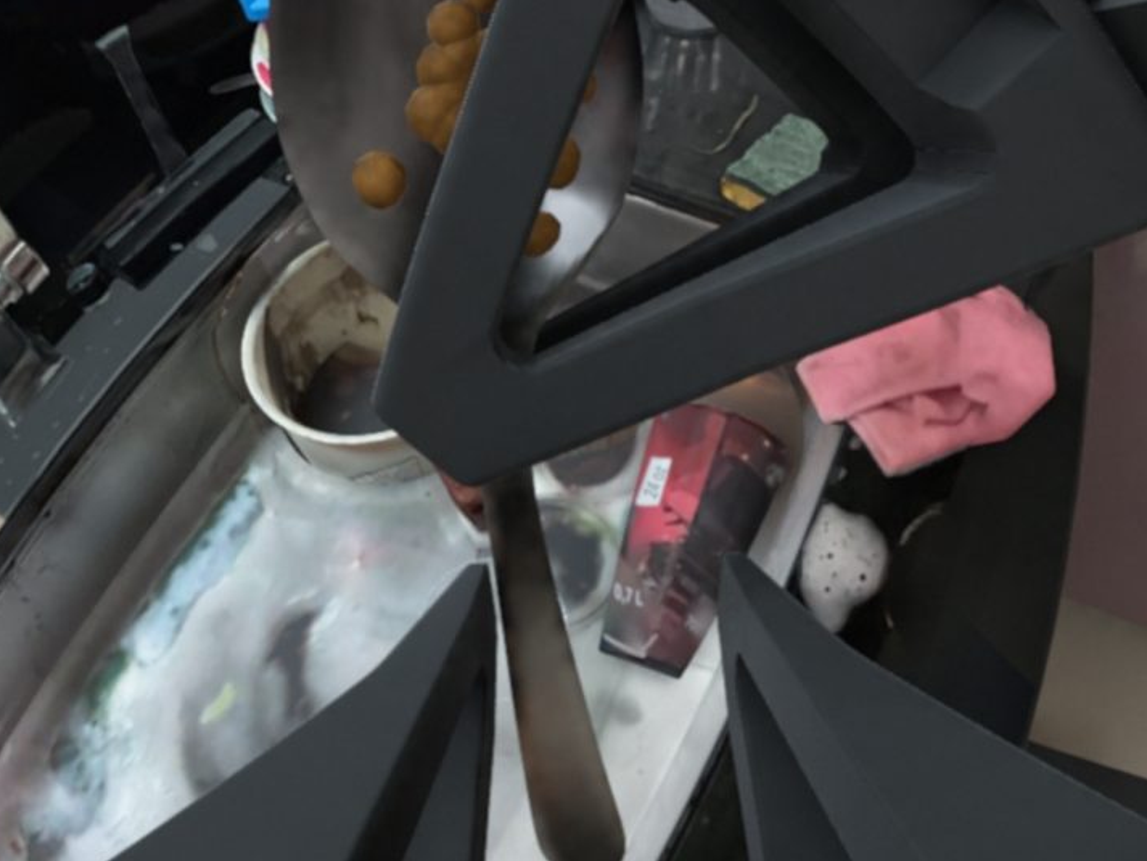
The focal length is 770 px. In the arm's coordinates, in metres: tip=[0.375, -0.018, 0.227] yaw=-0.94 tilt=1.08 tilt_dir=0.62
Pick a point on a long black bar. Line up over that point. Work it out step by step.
Long black bar: pixel (147, 238)
Spot straight below the gripper: (601, 759)
Offset right in the image ≈ -0.252 m
Offset up in the image ≈ 0.253 m
Image right, in the arm's axes = (cos(yaw), sin(yaw)) = (cos(-0.94), sin(-0.94)) = (0.590, -0.808)
Image up, in the arm's axes = (-sin(yaw), cos(yaw)) = (0.808, 0.590)
Move = offset right * image right + offset up * image up = -0.252 * (0.590, -0.808) + 0.253 * (0.808, 0.590) = (0.056, 0.353) m
New position = tip + move = (0.375, -0.018) + (0.056, 0.353) = (0.431, 0.335) m
Length of the move = sqrt(0.056^2 + 0.353^2) = 0.357 m
Lined up before the move (within 0.02 m)? 0.357 >= 0.02, so no
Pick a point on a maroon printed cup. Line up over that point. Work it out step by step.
Maroon printed cup: pixel (668, 596)
Spot straight below the gripper: (601, 759)
Offset right in the image ≈ 0.037 m
Offset up in the image ≈ 0.081 m
Image right, in the arm's axes = (cos(yaw), sin(yaw)) = (cos(-0.94), sin(-0.94)) = (0.590, -0.808)
Image up, in the arm's axes = (-sin(yaw), cos(yaw)) = (0.808, 0.590)
Move = offset right * image right + offset up * image up = 0.037 * (0.590, -0.808) + 0.081 * (0.808, 0.590) = (0.087, 0.018) m
New position = tip + move = (0.375, -0.018) + (0.087, 0.018) = (0.462, 0.000) m
Length of the move = sqrt(0.087^2 + 0.018^2) = 0.089 m
Lined up before the move (within 0.02 m)? 0.089 >= 0.02, so no
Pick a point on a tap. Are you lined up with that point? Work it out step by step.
Tap: pixel (24, 374)
Spot straight below the gripper: (601, 759)
Offset right in the image ≈ -0.309 m
Offset up in the image ≈ 0.164 m
Image right, in the arm's axes = (cos(yaw), sin(yaw)) = (cos(-0.94), sin(-0.94)) = (0.590, -0.808)
Image up, in the arm's axes = (-sin(yaw), cos(yaw)) = (0.808, 0.590)
Move = offset right * image right + offset up * image up = -0.309 * (0.590, -0.808) + 0.164 * (0.808, 0.590) = (-0.050, 0.346) m
New position = tip + move = (0.375, -0.018) + (-0.050, 0.346) = (0.325, 0.328) m
Length of the move = sqrt((-0.050)^2 + 0.346^2) = 0.350 m
Lined up (within 0.02 m)? 0.350 >= 0.02, so no
